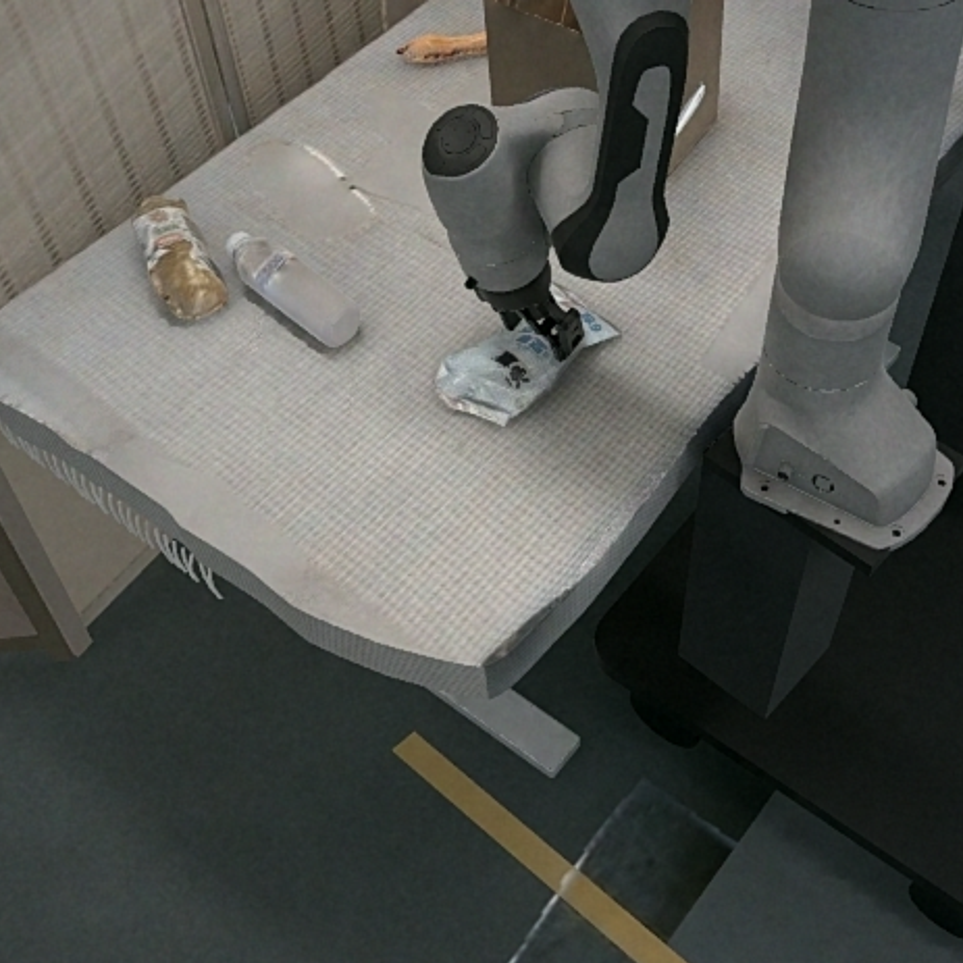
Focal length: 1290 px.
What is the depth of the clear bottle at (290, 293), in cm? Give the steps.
Real span ≈ 5.7 cm
Edge pixels: (279, 309), (311, 268)
Apparent span = √((311 - 279)² + (309 - 268)²) = 52 px
Depth = focal length × real span / apparent span = 1290 × 5.7 / 52 = 141.4 cm
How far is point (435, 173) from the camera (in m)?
1.078
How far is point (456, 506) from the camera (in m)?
1.283
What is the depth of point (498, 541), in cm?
125.8
